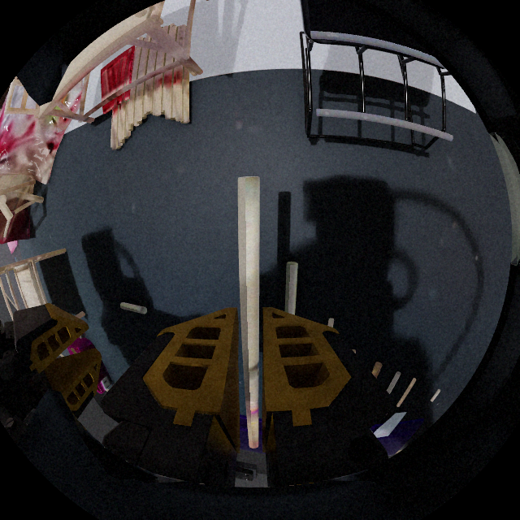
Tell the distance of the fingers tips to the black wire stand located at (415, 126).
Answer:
0.122 meters
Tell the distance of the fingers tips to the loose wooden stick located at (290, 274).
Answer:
0.049 meters
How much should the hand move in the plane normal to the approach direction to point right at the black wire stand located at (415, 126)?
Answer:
right 0.079 meters and up 0.091 meters
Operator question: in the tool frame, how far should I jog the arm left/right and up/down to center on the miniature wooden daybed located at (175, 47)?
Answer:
left 0.046 meters and up 0.144 meters
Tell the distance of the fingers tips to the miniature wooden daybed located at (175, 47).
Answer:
0.162 meters
